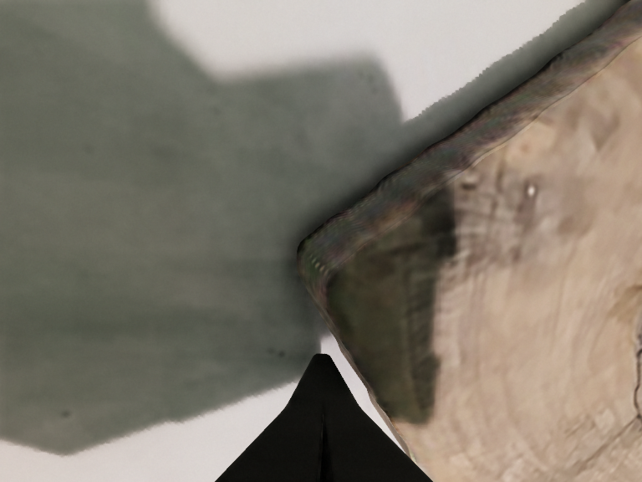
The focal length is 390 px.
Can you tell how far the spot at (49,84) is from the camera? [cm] Roughly 7.9 cm from the viewpoint.
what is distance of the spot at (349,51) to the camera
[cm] Maybe 9.8 cm.
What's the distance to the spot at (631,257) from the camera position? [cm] 11.3 cm from the camera.
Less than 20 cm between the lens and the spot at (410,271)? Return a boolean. true
